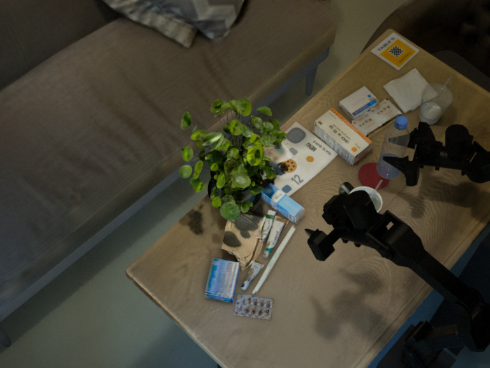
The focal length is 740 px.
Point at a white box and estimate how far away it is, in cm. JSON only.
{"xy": [357, 107], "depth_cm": 223.9}
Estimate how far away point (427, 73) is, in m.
2.338
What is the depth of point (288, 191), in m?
2.115
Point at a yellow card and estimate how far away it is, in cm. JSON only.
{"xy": [396, 55], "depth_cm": 237.0}
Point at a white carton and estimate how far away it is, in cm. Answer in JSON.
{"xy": [330, 128], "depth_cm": 216.6}
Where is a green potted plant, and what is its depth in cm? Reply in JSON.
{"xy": [243, 171], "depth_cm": 189.7}
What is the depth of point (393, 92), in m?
2.292
